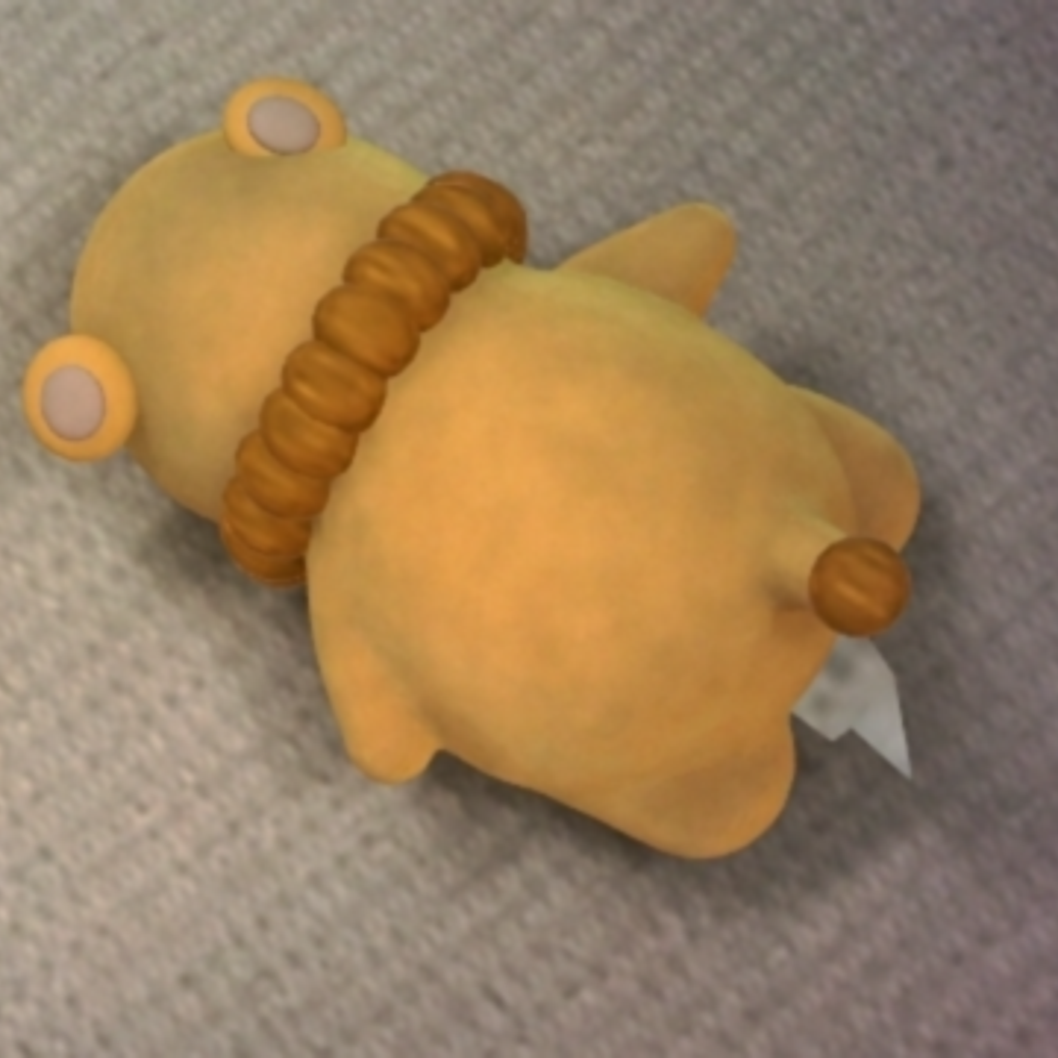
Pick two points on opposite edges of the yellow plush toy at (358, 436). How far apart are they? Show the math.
Physical size ≈ 20.3 cm
Opposite edges: (49, 343), (908, 603)
Apparent size = √((908 − 49)² + (603 − 343)²) = 897 px
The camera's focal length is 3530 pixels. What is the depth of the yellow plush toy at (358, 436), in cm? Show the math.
Distance = focal length × physical size ÷ apparent size = 3530 × 20.3 ÷ 897 = 79.9 cm
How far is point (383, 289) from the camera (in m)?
0.778
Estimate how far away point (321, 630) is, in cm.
79.7
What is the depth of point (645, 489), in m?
0.758
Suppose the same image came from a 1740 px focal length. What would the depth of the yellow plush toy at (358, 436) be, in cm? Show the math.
Distance = focal length × physical size ÷ apparent size = 1740 × 20.3 ÷ 897 = 39.4 cm
